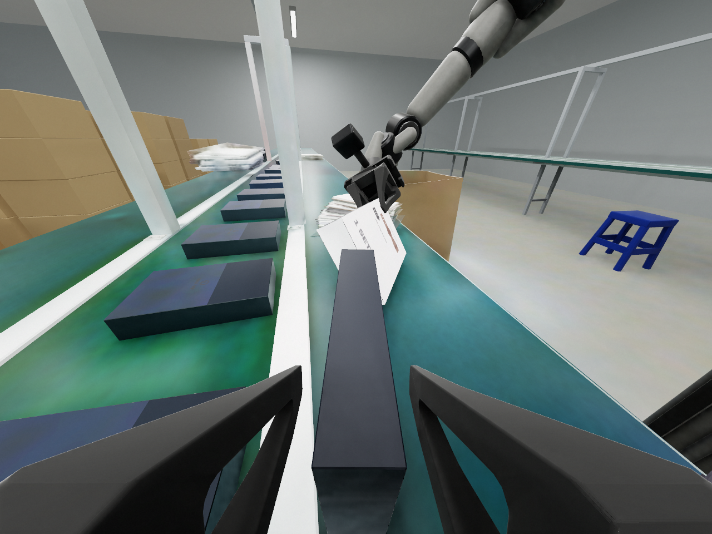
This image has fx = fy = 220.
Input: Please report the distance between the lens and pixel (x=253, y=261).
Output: Around 355 mm.
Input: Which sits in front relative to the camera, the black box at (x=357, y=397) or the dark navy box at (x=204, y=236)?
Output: The black box.
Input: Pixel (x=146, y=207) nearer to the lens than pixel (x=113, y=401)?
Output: Nope.
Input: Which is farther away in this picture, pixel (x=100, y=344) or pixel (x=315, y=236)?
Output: Pixel (x=315, y=236).
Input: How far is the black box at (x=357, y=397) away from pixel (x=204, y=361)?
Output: Around 218 mm.
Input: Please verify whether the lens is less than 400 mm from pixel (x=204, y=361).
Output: Yep.
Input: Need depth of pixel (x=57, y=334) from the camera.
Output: Around 263 mm.
